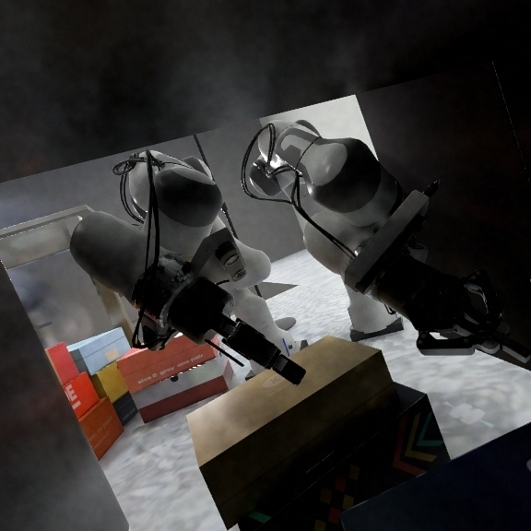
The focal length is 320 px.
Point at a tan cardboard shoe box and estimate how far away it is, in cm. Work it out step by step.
Position in the image: (283, 444)
Endpoints: (213, 499), (393, 382)
Size in pixels = √((393 - 213)² + (499 - 382)²) = 215 px
True size ≈ 28.2 cm
Distance = focal length × true size / size in pixels = 320 × 28.2 / 215 = 42.0 cm
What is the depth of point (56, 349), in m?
0.949
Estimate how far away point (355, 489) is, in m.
0.411
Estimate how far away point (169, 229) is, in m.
0.446
